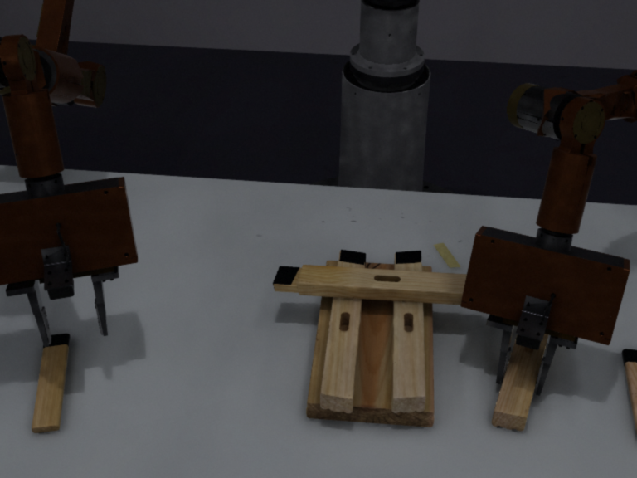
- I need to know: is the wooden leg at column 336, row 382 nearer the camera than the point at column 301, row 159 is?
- Yes.
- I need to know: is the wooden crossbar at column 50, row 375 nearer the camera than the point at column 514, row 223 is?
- Yes.
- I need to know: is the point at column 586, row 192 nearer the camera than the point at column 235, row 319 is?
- Yes.
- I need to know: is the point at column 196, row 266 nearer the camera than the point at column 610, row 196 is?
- Yes.
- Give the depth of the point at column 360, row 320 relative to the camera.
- Approx. 937 mm.
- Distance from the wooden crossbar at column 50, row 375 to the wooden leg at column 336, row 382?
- Approx. 324 mm.
